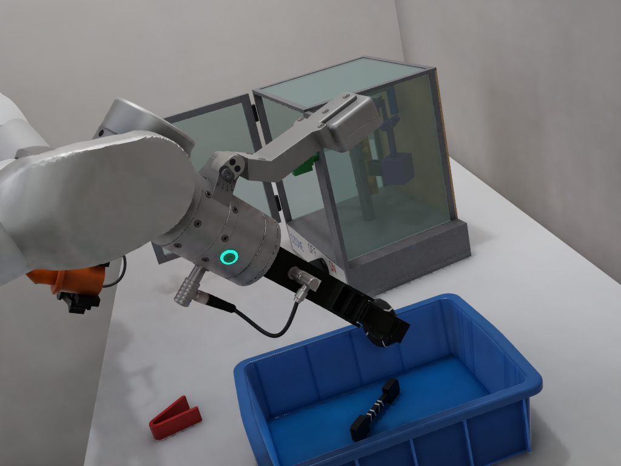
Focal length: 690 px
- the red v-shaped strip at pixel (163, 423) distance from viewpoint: 717 millimeters
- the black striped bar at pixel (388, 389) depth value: 682 millimeters
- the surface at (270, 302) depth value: 938 millimeters
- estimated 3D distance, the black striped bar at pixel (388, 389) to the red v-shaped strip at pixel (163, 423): 235 millimeters
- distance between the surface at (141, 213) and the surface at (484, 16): 736 millimeters
